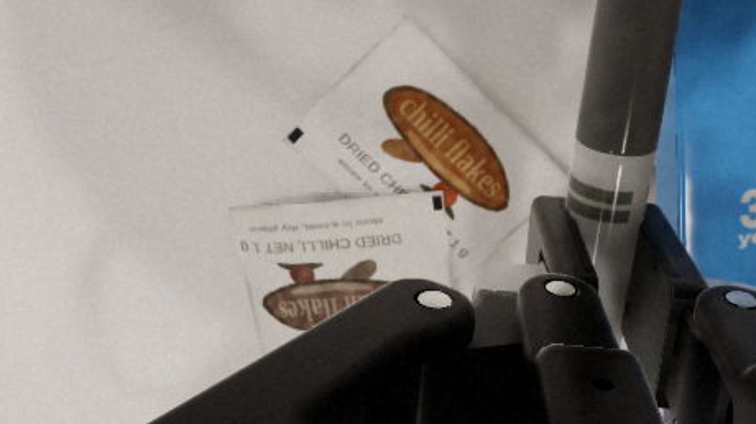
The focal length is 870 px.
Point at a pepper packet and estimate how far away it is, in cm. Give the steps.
Pixel: (401, 148)
Opposite edges: (342, 75), (506, 238)
Span in pixels = sqrt((506 - 342)^2 + (238 - 75)^2) = 231 px
True span ≈ 6.3 cm
Distance = focal length * true span / span in pixels = 870 * 6.3 / 231 = 23.7 cm
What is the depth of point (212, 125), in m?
0.23
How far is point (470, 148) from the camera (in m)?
0.23
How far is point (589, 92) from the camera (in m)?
0.15
